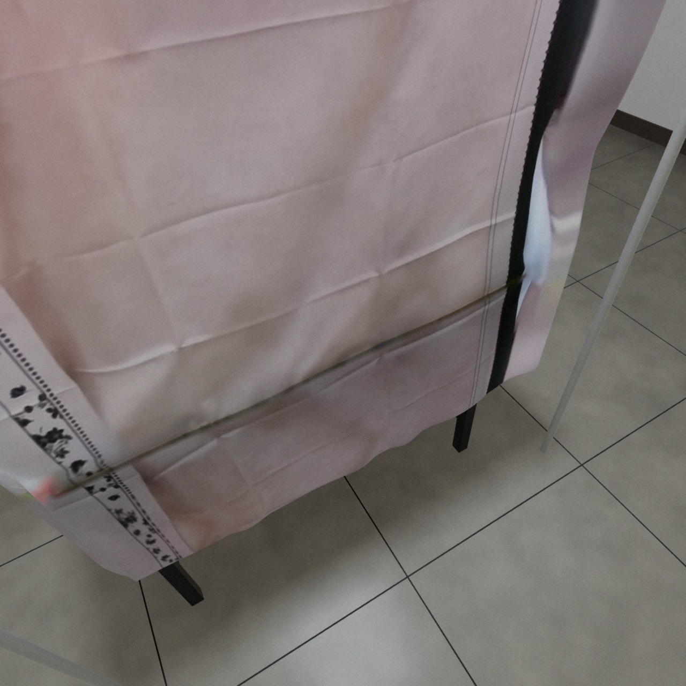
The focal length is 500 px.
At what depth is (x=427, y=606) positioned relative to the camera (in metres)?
1.30

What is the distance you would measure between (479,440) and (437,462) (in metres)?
0.17

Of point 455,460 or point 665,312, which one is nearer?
point 455,460

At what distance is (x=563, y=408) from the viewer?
140.5 centimetres

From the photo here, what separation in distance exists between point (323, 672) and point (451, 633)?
331 millimetres

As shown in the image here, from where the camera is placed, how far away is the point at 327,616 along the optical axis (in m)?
1.30

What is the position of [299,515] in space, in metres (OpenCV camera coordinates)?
(-0.130, 0.518, 1.494)

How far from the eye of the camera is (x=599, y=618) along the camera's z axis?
125.6cm

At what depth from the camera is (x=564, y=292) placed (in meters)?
2.08

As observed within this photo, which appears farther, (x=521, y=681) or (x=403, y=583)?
(x=403, y=583)

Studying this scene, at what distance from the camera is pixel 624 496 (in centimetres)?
146.8

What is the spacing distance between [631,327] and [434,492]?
3.484ft

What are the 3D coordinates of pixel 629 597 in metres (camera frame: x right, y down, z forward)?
(0.740, 0.657, 1.284)

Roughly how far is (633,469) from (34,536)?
1833 mm

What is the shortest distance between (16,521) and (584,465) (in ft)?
5.80

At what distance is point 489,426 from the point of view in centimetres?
166.0

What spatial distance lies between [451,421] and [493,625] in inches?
24.31

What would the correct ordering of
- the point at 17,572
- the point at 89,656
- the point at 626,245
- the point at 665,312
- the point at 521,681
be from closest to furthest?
the point at 626,245 < the point at 521,681 < the point at 89,656 < the point at 17,572 < the point at 665,312

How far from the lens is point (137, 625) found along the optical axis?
131.7 centimetres

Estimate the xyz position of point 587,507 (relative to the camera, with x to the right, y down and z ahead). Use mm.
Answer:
(714, 480, 1452)

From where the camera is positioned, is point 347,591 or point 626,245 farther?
point 347,591

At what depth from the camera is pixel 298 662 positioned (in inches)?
48.62

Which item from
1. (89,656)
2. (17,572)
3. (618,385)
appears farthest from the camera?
(618,385)
